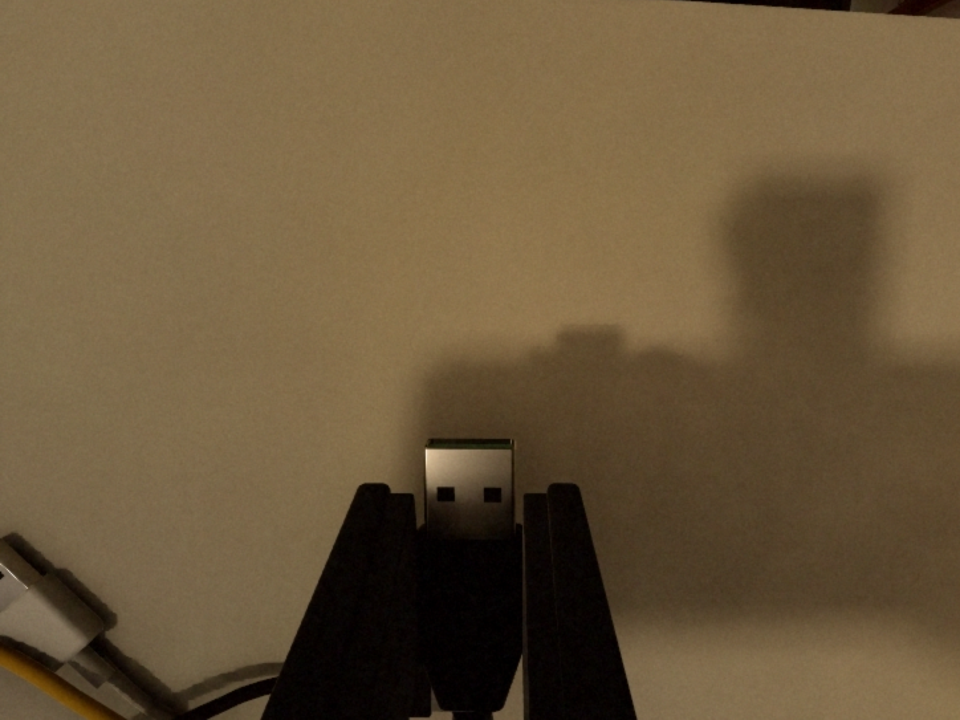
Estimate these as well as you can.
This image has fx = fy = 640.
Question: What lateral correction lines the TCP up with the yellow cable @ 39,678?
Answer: 92 mm left.

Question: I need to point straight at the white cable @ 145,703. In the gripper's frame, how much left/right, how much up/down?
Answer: 76 mm left, 72 mm down.

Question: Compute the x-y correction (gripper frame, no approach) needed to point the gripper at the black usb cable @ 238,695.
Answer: 53 mm left, 64 mm down.

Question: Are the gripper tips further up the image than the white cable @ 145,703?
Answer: Yes.

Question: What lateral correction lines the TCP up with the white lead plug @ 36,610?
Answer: 94 mm left.

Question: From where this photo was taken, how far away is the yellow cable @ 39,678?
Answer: 131 mm.

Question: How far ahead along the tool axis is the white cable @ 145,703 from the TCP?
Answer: 27 mm.

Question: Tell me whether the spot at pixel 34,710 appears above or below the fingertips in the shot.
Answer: Below.

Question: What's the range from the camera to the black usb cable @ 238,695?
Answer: 136 mm.

